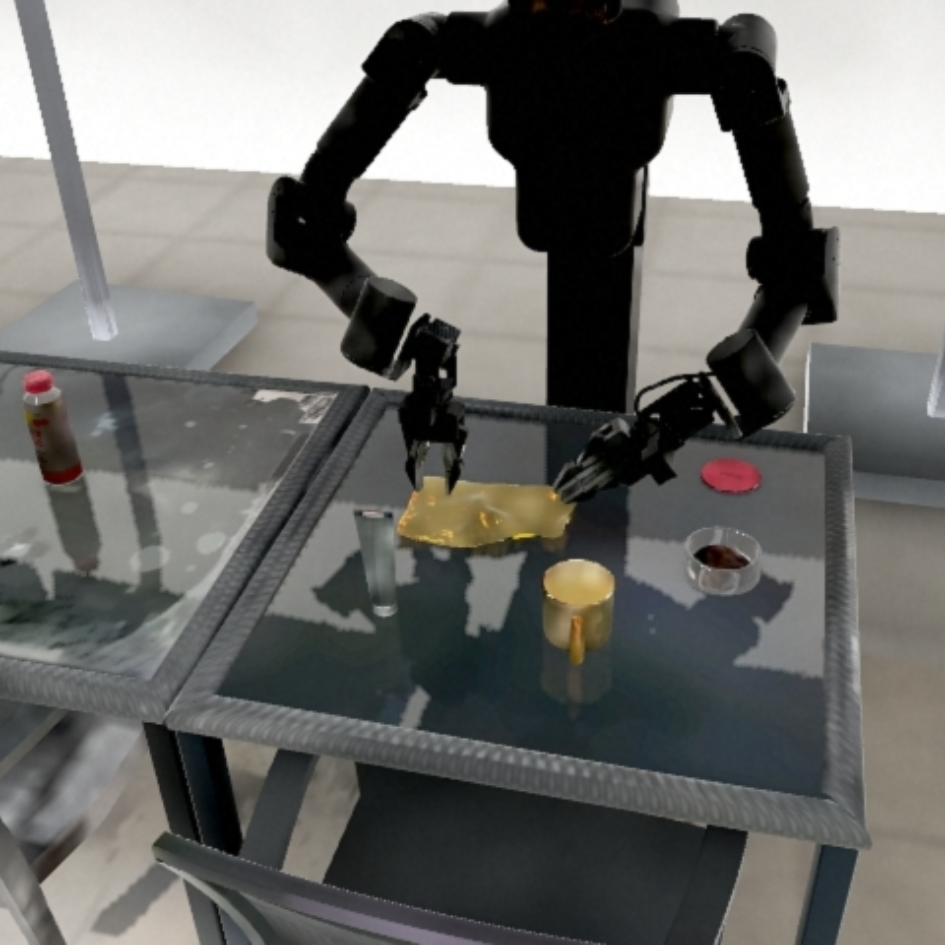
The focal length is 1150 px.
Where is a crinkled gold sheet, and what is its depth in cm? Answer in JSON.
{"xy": [506, 506], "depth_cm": 174.0}
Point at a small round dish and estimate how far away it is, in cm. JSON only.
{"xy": [711, 558], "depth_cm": 160.4}
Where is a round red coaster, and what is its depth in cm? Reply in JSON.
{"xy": [749, 479], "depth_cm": 179.3}
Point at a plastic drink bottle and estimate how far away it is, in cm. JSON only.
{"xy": [52, 402], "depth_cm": 174.5}
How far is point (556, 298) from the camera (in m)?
2.01
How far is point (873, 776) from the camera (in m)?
2.20
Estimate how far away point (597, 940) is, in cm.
149.8
